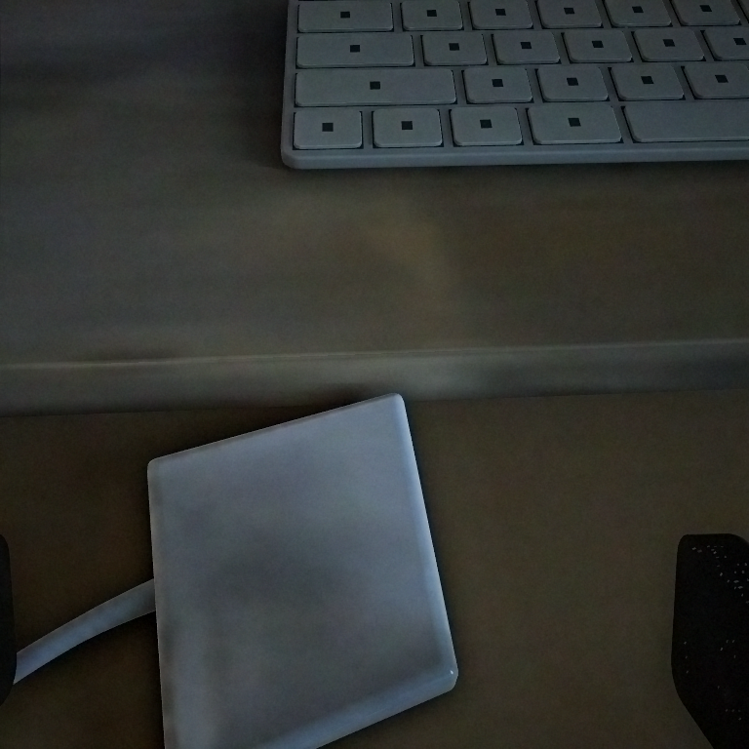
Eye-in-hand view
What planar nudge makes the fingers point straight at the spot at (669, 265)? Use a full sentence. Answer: The planar move that aligns the end effector with the spot at (669, 265) is 6.7cm to the right and 4.2cm up.
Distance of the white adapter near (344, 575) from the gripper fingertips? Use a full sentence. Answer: The white adapter near (344, 575) is located 1.6cm from the end effector's fingertips.
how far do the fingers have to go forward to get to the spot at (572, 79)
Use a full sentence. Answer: For the fingertips to be even with the spot at (572, 79), the arm must advance 9.4cm.
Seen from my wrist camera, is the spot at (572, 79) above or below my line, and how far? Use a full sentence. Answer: In the gripper frame, the vertical correction needed to align with the spot at (572, 79) is 8.8cm up.
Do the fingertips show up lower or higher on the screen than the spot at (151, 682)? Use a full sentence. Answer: In the shot, the fingertips appear higher than the spot at (151, 682).
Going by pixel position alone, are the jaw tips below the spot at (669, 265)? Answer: Yes.
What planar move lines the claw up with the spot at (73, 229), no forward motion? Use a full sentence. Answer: Relative to where the gripper currently aims, the spot at (73, 229) lies 6.2cm to the left and 5.0cm up.
